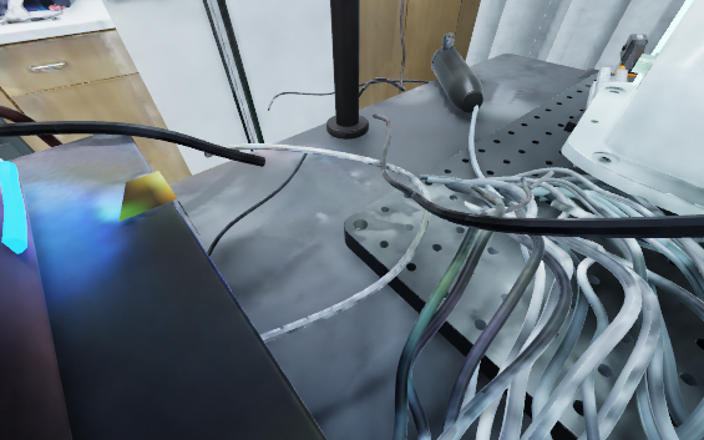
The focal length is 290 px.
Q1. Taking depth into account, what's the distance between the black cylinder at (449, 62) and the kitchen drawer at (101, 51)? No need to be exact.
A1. 133 cm.

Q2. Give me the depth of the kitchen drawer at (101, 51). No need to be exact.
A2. 108 cm.

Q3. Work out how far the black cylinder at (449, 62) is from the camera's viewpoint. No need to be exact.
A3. 40 cm.

